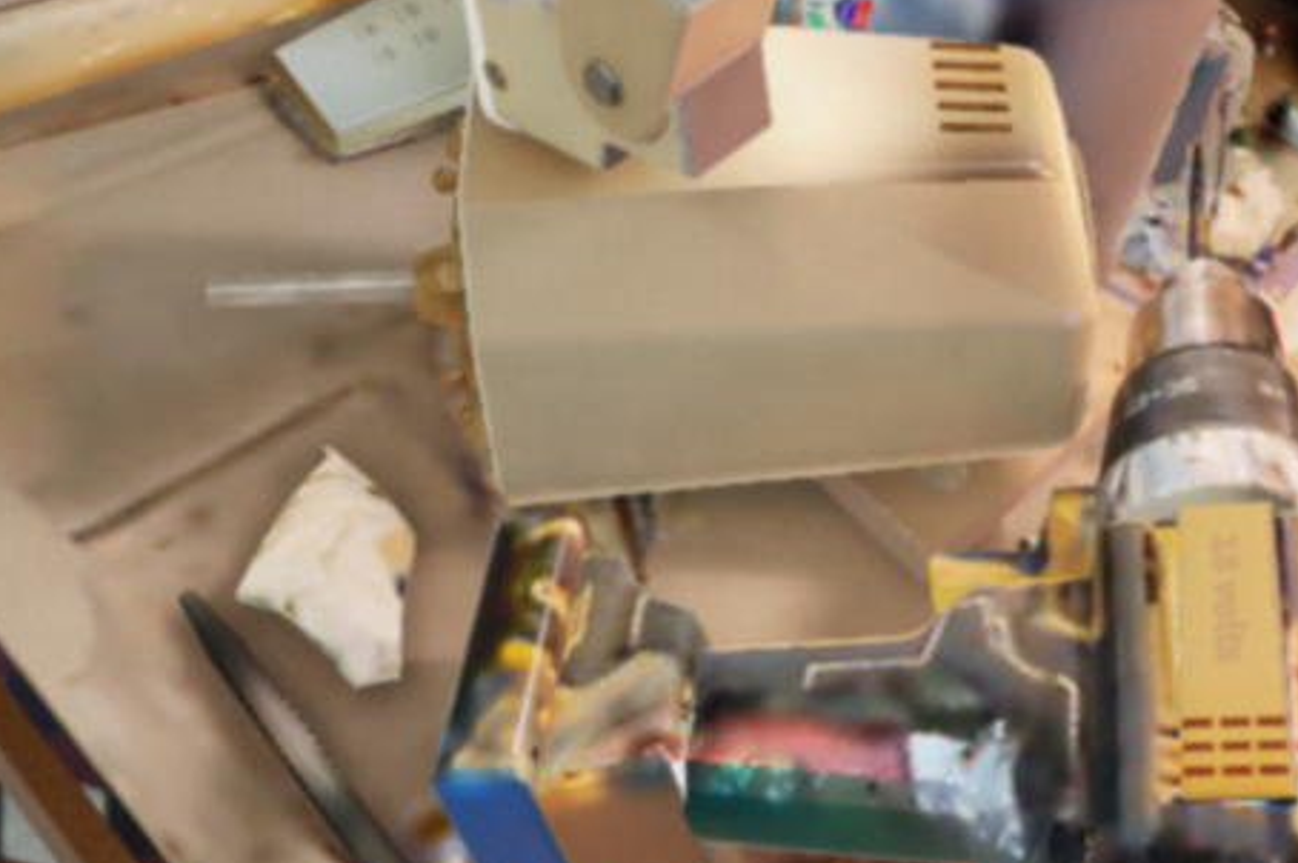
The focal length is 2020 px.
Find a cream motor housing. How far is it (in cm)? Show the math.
Pixel: (919, 284)
Edges: (471, 62), (979, 457)
Size in pixels = √((979 - 471)² + (457 - 62)²) = 643 px
Real size ≈ 16.5 cm
Depth = focal length · real size / size in pixels = 2020 · 16.5 / 643 = 51.8 cm
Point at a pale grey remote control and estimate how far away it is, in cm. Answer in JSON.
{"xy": [367, 90], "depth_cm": 64.9}
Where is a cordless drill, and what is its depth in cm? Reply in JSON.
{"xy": [1147, 772], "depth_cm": 41.8}
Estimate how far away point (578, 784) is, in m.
0.447
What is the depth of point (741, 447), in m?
0.533
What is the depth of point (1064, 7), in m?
0.545
